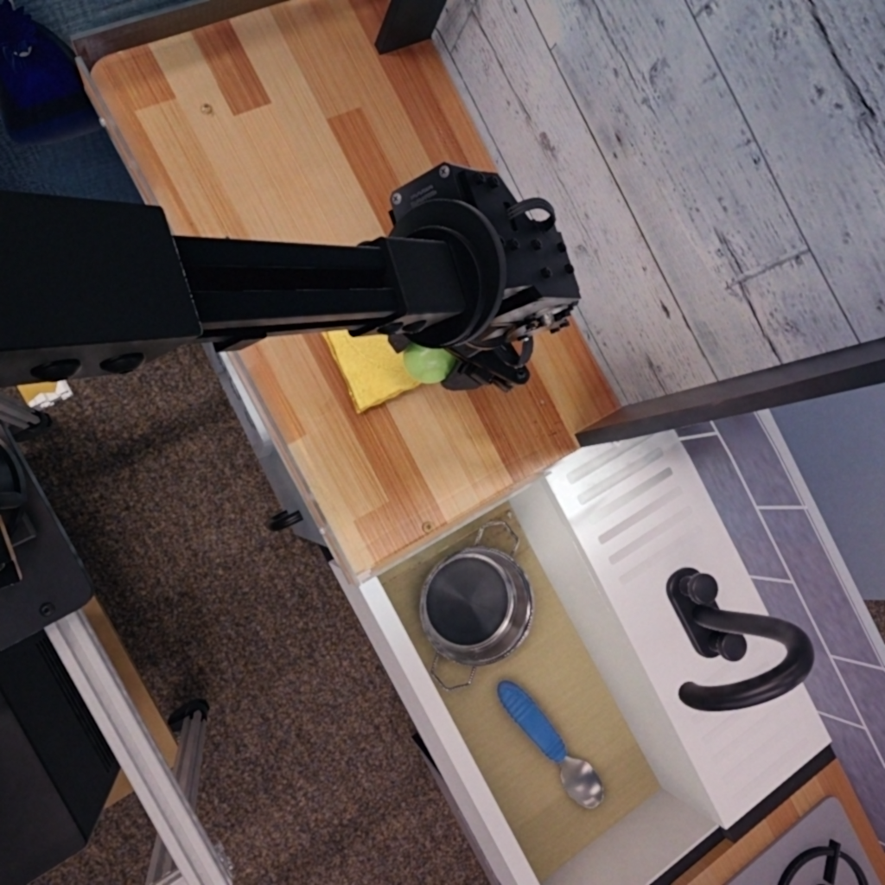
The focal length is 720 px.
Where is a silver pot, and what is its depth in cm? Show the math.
Position in the image: (491, 606)
Edges: (438, 562), (513, 651)
Size in the image = √((513 − 438)² + (651 − 562)²) = 116 px
True size ≈ 10.0 cm
Depth = focal length × true size ÷ size in the image = 720 × 10.0 ÷ 116 = 62.1 cm
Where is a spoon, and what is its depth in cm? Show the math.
Position in the image: (589, 786)
Edges: (497, 686), (600, 803)
Size in the image = √((600 − 497)² + (803 − 686)²) = 156 px
True size ≈ 13.7 cm
Depth = focal length × true size ÷ size in the image = 720 × 13.7 ÷ 156 = 63.2 cm
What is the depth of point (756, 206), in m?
0.36
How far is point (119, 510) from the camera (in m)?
0.95
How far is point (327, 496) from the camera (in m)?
0.50
